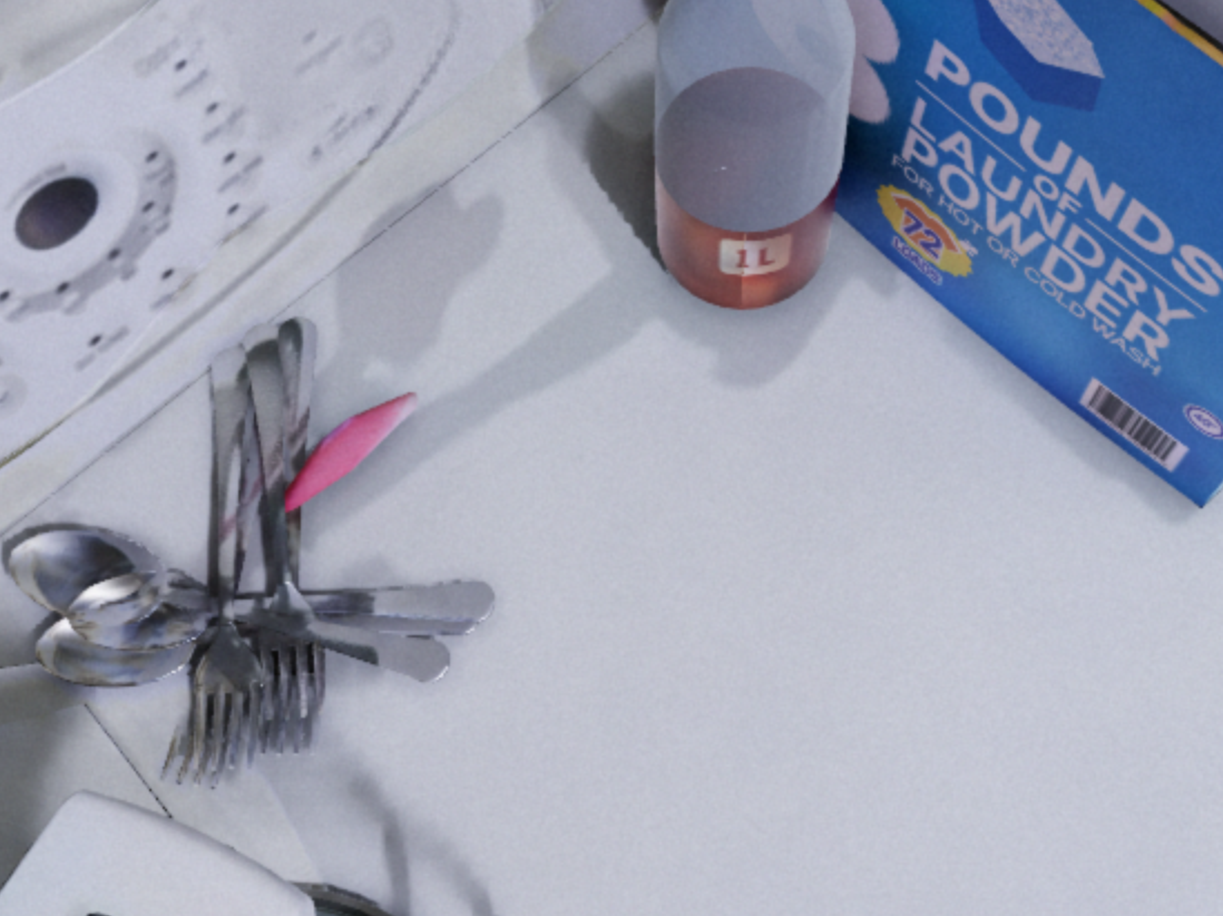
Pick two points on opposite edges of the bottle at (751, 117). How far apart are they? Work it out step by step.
Actual size ≈ 6.5 cm
Edge pixels: (655, 115), (846, 120)
Size in the image = √((846 − 655)² + (120 − 115)²) = 191 px
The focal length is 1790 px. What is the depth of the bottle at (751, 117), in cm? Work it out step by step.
Depth = focal length × actual size ÷ size in the image = 1790 × 6.5 ÷ 191 = 60.9 cm
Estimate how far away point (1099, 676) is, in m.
0.657
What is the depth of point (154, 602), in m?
0.695
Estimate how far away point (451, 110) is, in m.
0.753
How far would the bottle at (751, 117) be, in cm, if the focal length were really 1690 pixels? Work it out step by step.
Depth = focal length × actual size ÷ size in the image = 1690 × 6.5 ÷ 191 = 57.5 cm
